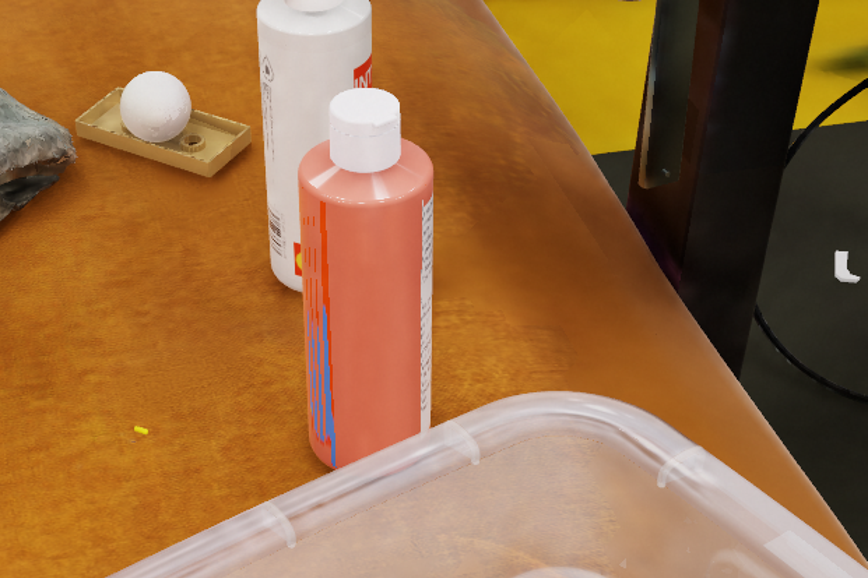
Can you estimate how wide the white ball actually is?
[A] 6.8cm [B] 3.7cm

B

